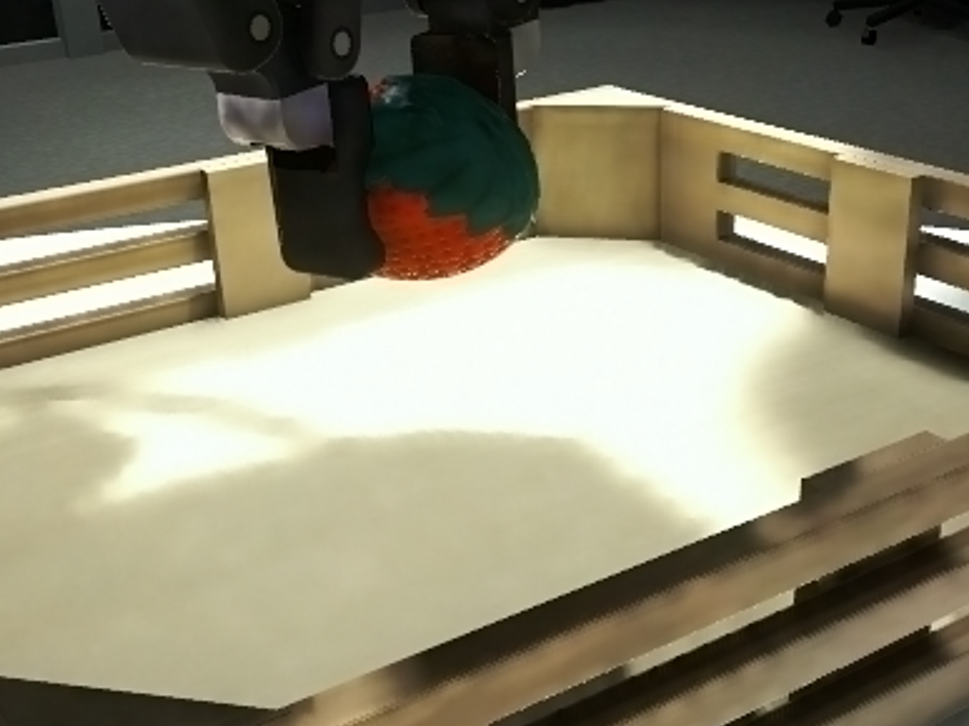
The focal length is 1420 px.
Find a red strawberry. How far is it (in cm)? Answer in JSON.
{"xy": [474, 201], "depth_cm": 25.9}
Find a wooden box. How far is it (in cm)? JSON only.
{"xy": [113, 717], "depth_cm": 18.4}
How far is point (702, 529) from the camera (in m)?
0.318
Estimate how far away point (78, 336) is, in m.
0.432
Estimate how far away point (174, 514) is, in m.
0.335
